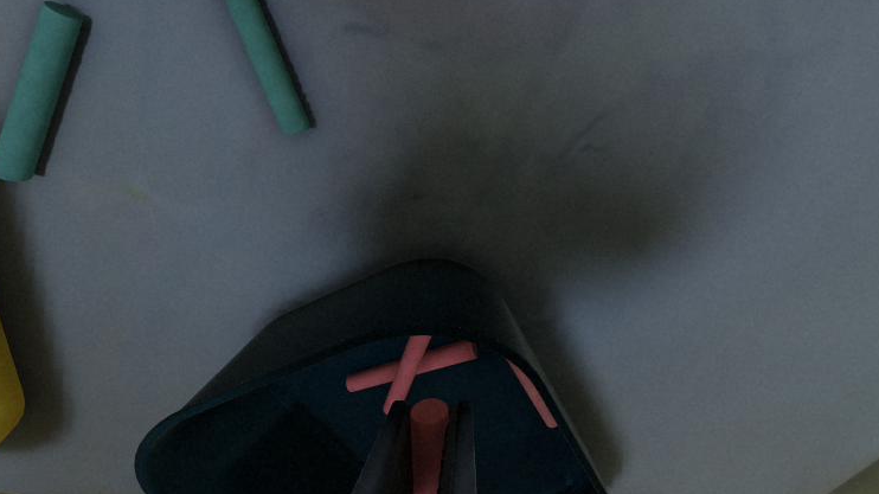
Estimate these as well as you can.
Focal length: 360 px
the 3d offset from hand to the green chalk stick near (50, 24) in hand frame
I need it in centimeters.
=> 12.9 centimeters left, then 13.0 centimeters up, then 2.8 centimeters forward
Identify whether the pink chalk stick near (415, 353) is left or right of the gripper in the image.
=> left
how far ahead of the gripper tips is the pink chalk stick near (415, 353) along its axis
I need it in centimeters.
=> 6.7 centimeters
